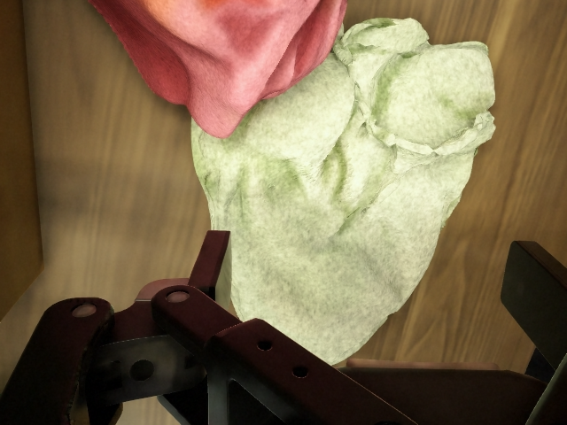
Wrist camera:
From the hand's current position, the point at [75, 50] is to the left.
The distance separating the point at [178, 87] from the fingertips is 150 mm.
The gripper's remaining advance to be level with the point at [75, 50] is 180 mm.
